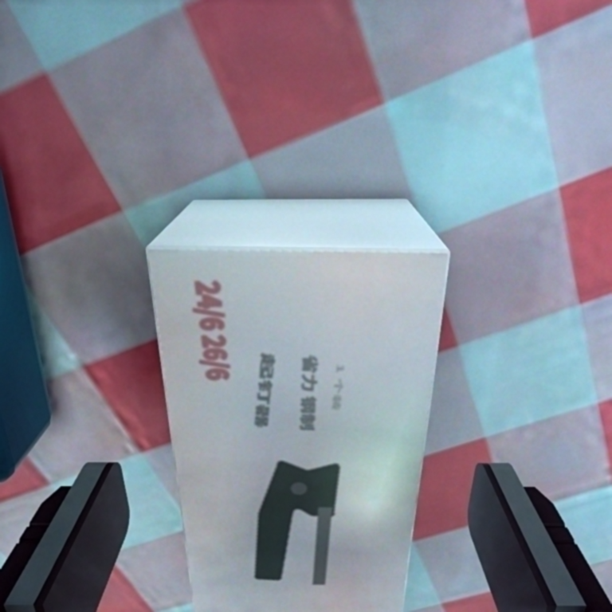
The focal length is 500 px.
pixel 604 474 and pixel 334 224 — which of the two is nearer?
pixel 334 224

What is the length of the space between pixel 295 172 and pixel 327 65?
29mm

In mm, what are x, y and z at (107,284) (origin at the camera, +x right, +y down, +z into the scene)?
(-62, -7, 156)

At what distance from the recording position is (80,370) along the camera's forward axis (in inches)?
6.66

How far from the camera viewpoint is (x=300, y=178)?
5.61 inches

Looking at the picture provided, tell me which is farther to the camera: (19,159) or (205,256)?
(19,159)

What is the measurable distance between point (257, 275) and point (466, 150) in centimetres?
7.5

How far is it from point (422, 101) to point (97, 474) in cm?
12.3

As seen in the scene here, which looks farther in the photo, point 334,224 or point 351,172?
point 351,172

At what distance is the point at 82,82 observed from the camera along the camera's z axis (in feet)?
0.434

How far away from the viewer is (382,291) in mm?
105

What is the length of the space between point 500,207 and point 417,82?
43 millimetres

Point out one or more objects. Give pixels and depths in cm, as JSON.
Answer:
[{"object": "small white box", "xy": [314, 468], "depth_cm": 12.5}]

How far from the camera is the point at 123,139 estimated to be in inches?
5.44

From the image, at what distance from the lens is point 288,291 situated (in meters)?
0.105

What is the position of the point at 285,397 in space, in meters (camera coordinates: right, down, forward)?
(-0.005, 0.021, 0.116)

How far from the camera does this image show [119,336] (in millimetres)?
164

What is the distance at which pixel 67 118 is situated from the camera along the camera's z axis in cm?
13.6
